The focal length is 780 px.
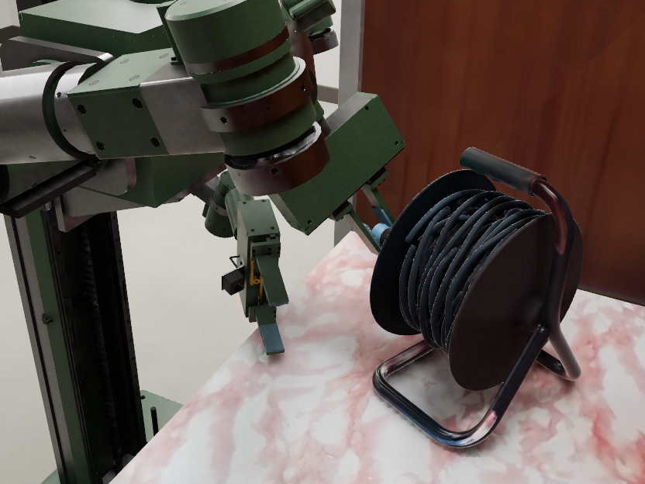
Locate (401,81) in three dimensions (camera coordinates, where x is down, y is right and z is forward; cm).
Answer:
(-25.8, 12.7, 124.5)

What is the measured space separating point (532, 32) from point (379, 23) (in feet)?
0.79

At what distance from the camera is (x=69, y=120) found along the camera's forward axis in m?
0.50

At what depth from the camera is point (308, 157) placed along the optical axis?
0.46 metres

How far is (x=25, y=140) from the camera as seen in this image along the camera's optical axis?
52.6 centimetres

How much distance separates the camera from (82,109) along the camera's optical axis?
1.607ft

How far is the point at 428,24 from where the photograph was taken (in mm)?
1180

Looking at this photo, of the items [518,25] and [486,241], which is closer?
[486,241]

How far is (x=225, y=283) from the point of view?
1.03m

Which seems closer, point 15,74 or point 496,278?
point 15,74

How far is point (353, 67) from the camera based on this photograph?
125.4cm

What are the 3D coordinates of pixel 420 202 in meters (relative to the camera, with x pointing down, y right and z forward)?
(-0.046, 0.112, 0.884)

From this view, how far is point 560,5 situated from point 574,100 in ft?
0.46

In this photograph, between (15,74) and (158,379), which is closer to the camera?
(15,74)

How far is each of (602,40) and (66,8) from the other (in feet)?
2.32

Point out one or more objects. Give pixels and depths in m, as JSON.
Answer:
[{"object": "black cable reel", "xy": [497, 316], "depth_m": 0.840}]

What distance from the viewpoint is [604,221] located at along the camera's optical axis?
119.7 centimetres

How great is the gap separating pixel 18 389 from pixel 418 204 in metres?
1.55
